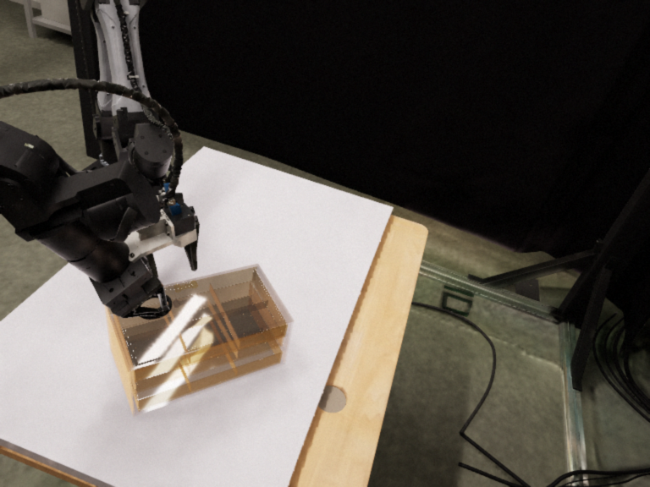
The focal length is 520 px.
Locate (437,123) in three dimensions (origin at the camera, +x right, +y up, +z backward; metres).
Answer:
(0.399, 0.426, -1.833)

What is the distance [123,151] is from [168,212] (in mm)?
265

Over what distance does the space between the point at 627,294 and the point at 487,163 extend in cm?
68.3

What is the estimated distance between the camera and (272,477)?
67.4 centimetres

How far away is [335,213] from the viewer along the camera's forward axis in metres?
1.169

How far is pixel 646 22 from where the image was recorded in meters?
1.403

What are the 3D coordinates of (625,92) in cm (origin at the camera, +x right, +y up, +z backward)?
(90.6, 45.6, -155.4)

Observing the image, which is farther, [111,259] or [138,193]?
[111,259]

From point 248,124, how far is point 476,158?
93.3cm

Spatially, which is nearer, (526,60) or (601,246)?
(526,60)

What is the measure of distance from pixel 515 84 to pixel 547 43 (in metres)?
0.148

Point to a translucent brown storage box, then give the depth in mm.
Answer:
[200, 337], 702 mm

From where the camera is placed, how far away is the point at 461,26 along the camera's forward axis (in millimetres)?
1624

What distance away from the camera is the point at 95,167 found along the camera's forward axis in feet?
3.629

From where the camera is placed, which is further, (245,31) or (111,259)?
(245,31)

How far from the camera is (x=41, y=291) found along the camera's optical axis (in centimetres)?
84.7

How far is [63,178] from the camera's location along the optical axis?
555mm

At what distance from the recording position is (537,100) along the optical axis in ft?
5.486
